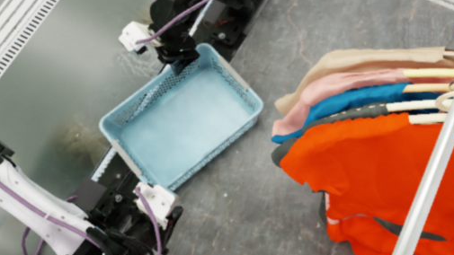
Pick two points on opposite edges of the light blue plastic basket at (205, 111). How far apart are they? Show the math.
Real size ≈ 30.2 cm
Edge pixels: (126, 163), (237, 72)
Size in pixels = √((237 - 126)² + (163 - 72)²) = 144 px
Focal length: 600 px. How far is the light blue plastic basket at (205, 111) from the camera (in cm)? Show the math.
Depth = focal length · real size / size in pixels = 600 · 30.2 / 144 = 125.8 cm
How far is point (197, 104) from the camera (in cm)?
137.2
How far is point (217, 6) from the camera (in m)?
1.47
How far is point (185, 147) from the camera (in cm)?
133.4
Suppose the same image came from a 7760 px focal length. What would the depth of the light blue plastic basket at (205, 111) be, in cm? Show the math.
Depth = focal length · real size / size in pixels = 7760 · 30.2 / 144 = 1627.4 cm
